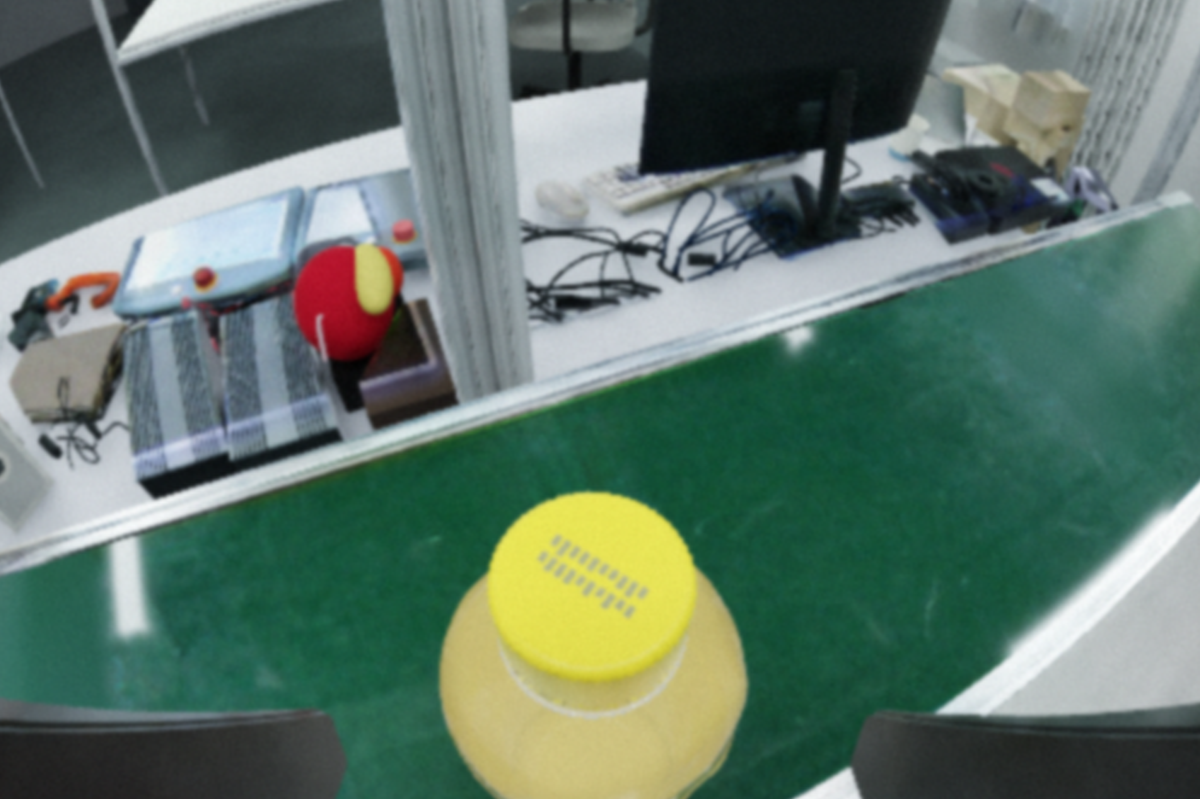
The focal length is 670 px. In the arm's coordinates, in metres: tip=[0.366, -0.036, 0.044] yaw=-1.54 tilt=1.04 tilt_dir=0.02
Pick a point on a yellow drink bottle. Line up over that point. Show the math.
Yellow drink bottle: pixel (532, 749)
Spot straight below the gripper: (596, 779)
Offset right in the picture ≈ -0.012 m
Offset up in the picture ≈ 0.005 m
Picture right, in the arm's axes = (cos(yaw), sin(yaw)) = (cos(-1.54), sin(-1.54)) = (0.031, -1.000)
Picture up, in the arm's axes = (-sin(yaw), cos(yaw)) = (1.000, 0.031)
Move = offset right · picture right + offset up · picture up = -0.012 · (0.031, -1.000) + 0.005 · (1.000, 0.031) = (0.005, 0.012) m
New position = tip + move = (0.366, -0.036) + (0.005, 0.012) = (0.371, -0.024) m
Distance to move = √(0.005² + 0.012²) = 0.013 m
Lined up to begin with (within 0.02 m)? 0.013 < 0.02, so yes
